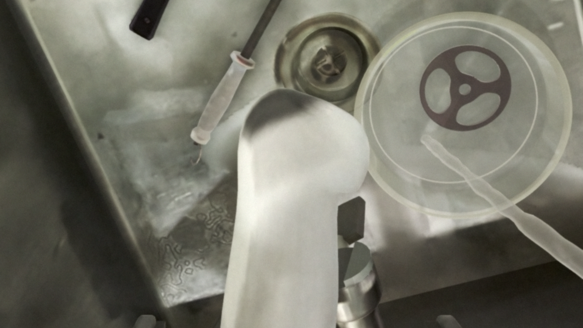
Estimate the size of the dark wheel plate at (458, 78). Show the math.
Actual span ≈ 9.9 cm
Opposite edges: (446, 49), (484, 126)
Apparent span = √((484 - 446)² + (126 - 49)²) = 86 px
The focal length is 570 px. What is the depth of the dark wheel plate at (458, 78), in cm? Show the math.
Depth = focal length × actual span / apparent span = 570 × 9.9 / 86 = 65.6 cm
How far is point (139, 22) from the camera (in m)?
0.65
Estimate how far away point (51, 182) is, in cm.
63.0
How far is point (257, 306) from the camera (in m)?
0.15
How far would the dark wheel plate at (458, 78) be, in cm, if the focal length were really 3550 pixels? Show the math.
Depth = focal length × actual span / apparent span = 3550 × 9.9 / 86 = 408.7 cm
